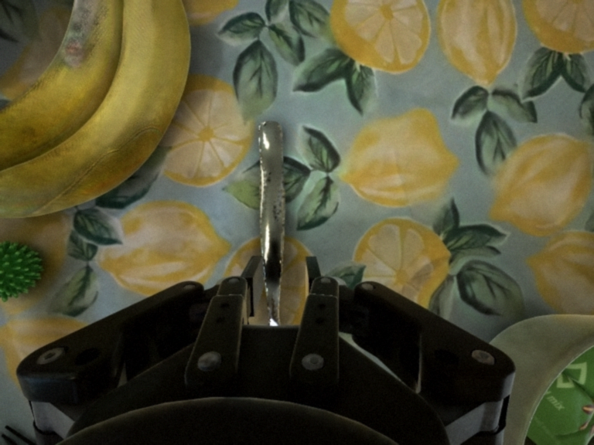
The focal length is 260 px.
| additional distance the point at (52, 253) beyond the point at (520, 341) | 0.9 in. |
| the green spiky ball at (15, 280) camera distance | 6.1 in. |
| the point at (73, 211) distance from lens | 6.9 in. |
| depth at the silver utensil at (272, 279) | 6.7 in. |
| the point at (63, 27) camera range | 6.9 in. |
